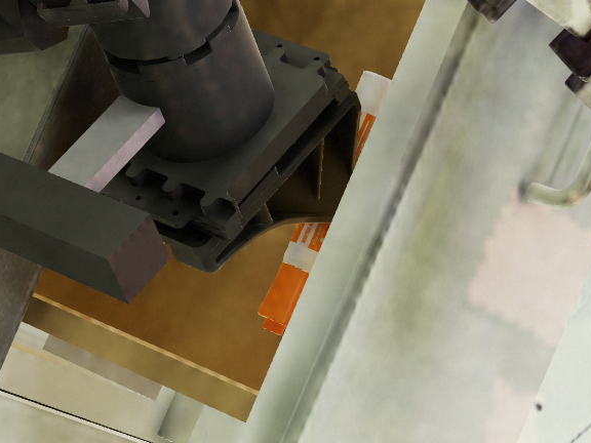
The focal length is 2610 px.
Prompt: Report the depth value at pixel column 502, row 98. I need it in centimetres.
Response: 105.4

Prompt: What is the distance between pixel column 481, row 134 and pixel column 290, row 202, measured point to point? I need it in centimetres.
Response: 8.8

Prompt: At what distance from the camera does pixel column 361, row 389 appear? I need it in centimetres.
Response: 103.8

